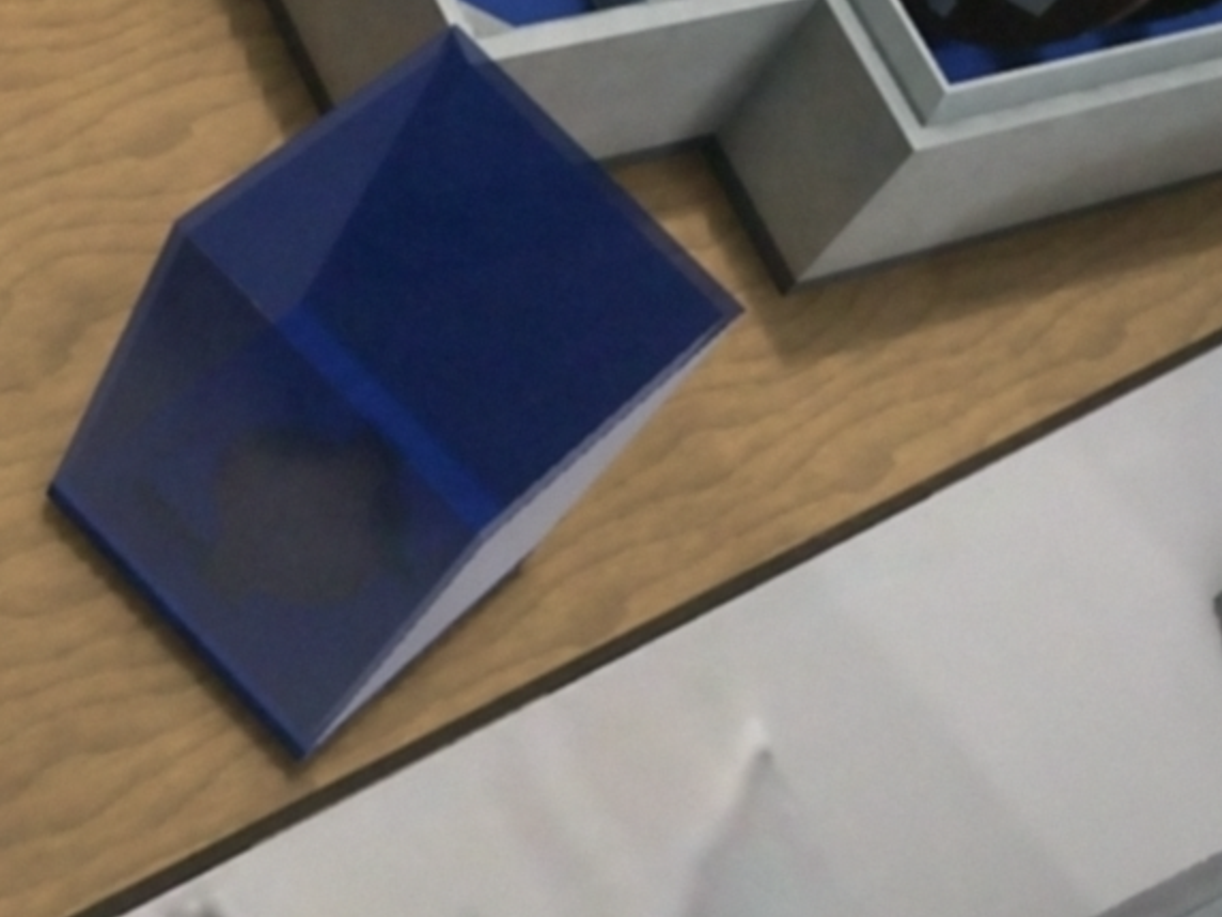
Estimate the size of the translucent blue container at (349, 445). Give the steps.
Physical size ≈ 9.4 cm
Opposite edges: (142, 598), (587, 152)
Size in pixels = sqrt((587 - 142)^2 + (598 - 152)^2) = 630 px
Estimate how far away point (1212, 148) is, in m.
0.461
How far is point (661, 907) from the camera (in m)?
0.375
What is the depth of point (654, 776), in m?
0.385
